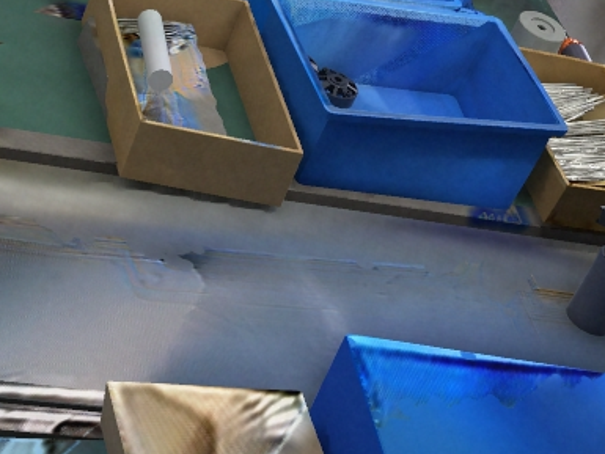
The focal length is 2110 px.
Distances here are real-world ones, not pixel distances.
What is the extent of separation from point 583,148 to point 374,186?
0.41m

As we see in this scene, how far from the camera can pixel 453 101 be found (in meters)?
3.38

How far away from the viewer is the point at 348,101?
3.23m

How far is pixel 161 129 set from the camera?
2.86 m

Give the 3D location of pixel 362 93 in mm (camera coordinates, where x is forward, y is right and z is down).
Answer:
(3292, 93, -208)

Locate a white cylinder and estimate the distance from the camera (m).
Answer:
(154, 51), 3.010 m

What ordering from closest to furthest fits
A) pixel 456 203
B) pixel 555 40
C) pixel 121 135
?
pixel 121 135 → pixel 456 203 → pixel 555 40

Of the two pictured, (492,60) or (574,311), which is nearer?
(574,311)

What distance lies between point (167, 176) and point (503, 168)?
0.54 m

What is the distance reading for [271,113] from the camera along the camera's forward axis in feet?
9.99

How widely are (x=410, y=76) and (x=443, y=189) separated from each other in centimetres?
28.0

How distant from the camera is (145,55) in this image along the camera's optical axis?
9.901 ft

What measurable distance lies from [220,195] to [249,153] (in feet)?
0.27

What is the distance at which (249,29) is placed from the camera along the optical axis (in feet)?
10.37

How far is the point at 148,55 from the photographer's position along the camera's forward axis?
9.872 feet

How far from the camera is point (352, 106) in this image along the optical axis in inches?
128.06

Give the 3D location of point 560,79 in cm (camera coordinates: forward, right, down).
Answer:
(345.5, 42.1, -24.1)

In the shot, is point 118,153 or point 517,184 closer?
point 118,153
